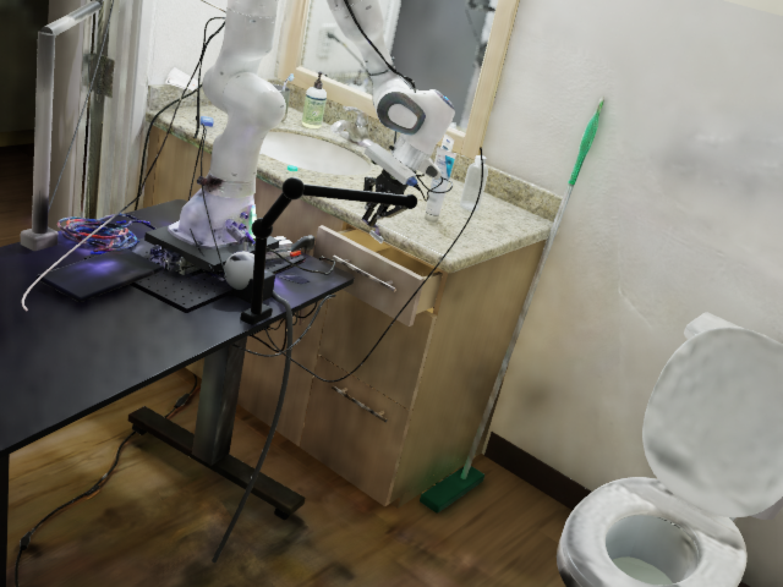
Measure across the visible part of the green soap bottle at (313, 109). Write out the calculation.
Real size ≈ 12.8 cm
Edges: (310, 128), (317, 89)
Size in the image = √((317 - 310)² + (128 - 89)²) = 40 px
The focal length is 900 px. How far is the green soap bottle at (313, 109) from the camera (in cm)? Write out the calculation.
Depth = focal length × real size / size in the image = 900 × 12.8 / 40 = 288.0 cm
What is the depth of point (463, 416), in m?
2.756
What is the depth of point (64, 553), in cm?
225.3
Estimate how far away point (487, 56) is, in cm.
264.9
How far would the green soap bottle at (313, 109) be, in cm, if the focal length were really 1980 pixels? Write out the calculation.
Depth = focal length × real size / size in the image = 1980 × 12.8 / 40 = 633.6 cm
